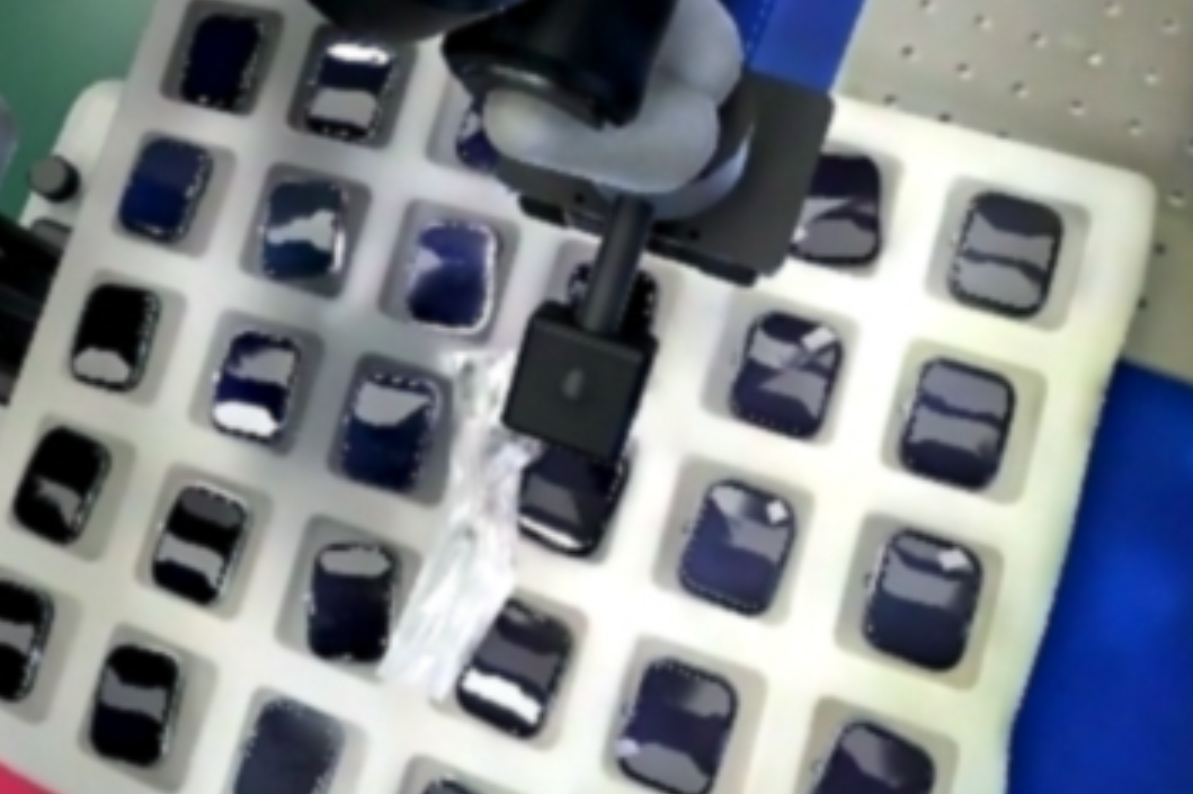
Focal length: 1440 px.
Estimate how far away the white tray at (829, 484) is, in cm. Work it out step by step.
Physical span ≈ 46.3 cm
Opposite edges: (12, 395), (1040, 641)
Apparent span = √((1040 - 12)² + (641 - 395)²) = 1057 px
Depth = focal length · physical span / apparent span = 1440 · 46.3 / 1057 = 63.1 cm
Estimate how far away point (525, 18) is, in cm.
37.2
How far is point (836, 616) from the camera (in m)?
0.567
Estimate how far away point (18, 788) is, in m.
0.949
